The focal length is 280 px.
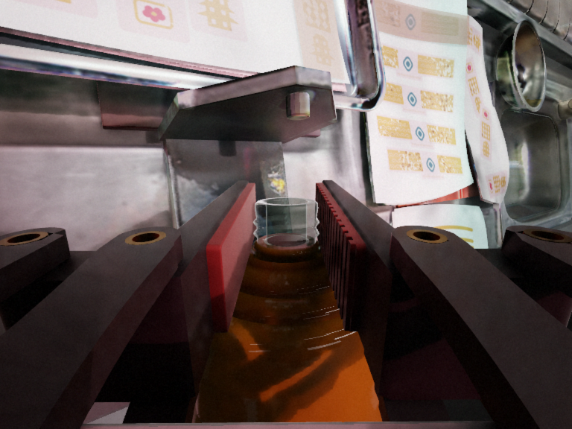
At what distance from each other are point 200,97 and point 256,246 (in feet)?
0.304

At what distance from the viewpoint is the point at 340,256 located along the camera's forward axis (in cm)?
6.8

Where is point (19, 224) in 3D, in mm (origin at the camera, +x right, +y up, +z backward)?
(-171, -6, -181)

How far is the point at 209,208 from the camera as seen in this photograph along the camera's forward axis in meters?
0.079

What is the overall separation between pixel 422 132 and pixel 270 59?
26.4 cm

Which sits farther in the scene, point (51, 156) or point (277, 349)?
point (51, 156)

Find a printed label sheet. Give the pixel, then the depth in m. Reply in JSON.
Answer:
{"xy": [428, 75], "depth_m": 0.401}

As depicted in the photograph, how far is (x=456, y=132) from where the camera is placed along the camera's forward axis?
0.433 m

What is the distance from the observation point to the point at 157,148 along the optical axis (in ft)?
0.734

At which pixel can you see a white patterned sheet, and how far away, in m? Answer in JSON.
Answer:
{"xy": [442, 28], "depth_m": 0.397}

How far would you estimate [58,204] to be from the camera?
0.191m

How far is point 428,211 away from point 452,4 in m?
0.298

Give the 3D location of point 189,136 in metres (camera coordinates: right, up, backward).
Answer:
(-0.073, 0.059, -0.214)

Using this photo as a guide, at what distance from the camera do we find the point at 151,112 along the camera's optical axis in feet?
0.699

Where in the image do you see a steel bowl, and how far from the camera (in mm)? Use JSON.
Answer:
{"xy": [523, 65], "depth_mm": 578}

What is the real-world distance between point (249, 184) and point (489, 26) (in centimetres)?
66.0

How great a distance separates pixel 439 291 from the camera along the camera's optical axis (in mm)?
30

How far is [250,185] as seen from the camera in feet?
0.385

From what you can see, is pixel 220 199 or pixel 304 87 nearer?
pixel 220 199

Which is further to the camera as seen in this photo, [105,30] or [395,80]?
[395,80]
